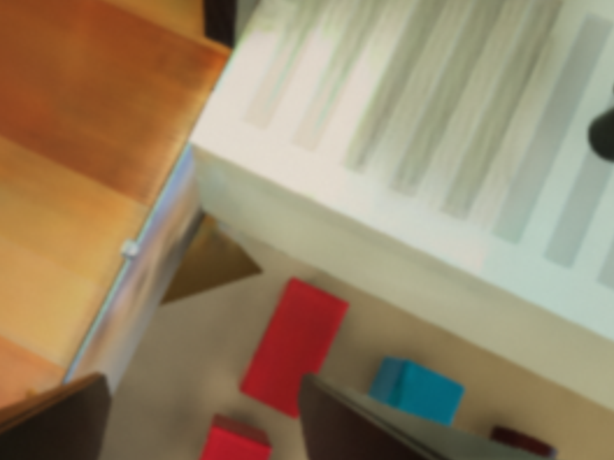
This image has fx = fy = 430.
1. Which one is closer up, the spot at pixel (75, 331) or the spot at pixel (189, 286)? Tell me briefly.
That's the spot at pixel (75, 331).
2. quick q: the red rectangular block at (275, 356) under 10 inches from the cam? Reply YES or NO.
YES.
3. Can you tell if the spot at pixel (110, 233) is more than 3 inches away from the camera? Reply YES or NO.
YES.
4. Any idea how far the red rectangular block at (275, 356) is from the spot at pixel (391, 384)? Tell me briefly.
They're about 2.2 inches apart.
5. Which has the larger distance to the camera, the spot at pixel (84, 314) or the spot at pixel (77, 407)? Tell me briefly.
The spot at pixel (84, 314) is the more distant one.
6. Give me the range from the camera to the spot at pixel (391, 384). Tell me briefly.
8.1 inches, roughly.
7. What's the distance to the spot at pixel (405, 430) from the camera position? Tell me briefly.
The spot at pixel (405, 430) sits about 2.3 inches away.
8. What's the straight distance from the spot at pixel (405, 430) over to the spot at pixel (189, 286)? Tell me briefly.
About 7.1 inches apart.
